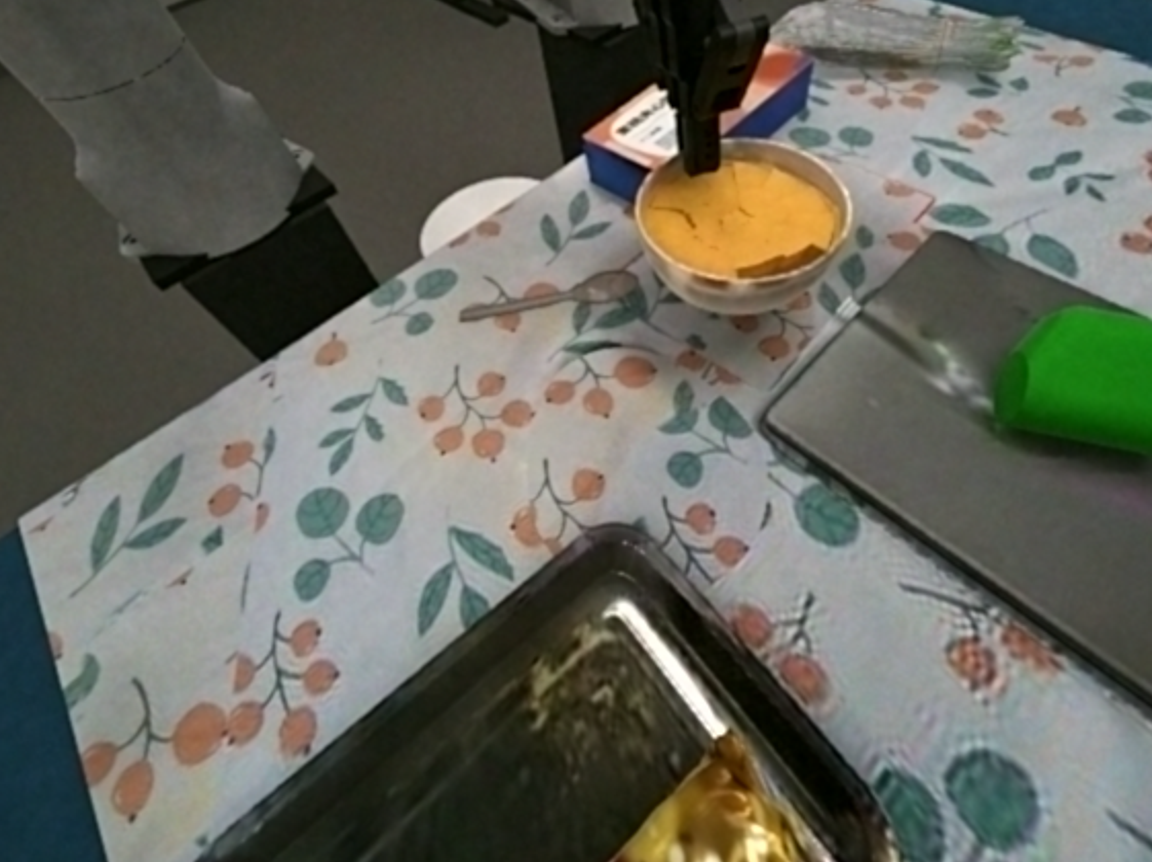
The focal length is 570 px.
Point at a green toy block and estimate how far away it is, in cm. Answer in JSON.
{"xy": [1130, 388], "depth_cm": 27.7}
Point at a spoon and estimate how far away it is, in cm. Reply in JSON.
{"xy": [608, 282], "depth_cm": 42.8}
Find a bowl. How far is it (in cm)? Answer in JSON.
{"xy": [697, 286], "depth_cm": 30.1}
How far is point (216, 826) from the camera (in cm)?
26.0
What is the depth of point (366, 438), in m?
0.37
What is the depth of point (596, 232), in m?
0.47
